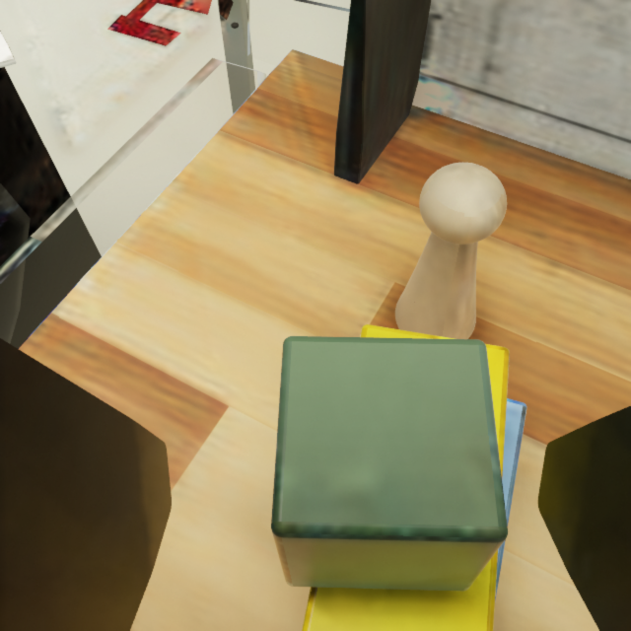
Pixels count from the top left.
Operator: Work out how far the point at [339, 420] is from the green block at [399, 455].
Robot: 0.9 cm.
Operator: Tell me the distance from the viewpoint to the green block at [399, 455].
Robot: 8.8 cm.
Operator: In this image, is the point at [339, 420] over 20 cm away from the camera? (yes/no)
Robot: No.
